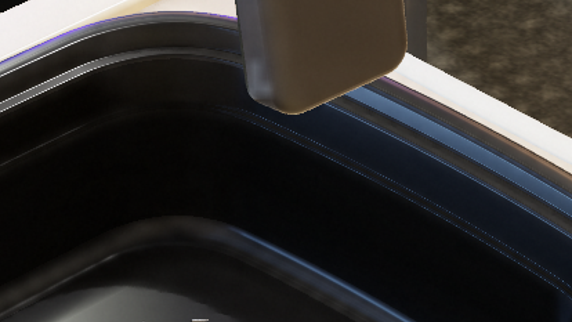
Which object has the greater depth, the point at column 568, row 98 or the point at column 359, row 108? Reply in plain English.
I think the point at column 568, row 98.
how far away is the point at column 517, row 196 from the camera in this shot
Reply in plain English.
20.7 inches, roughly.
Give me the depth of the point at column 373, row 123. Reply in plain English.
The depth is 21.5 inches.
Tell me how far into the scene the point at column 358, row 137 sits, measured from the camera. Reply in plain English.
21.6 inches from the camera.
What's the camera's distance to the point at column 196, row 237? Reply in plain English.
The depth is 22.7 inches.
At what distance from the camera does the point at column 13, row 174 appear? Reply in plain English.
21.7 inches.
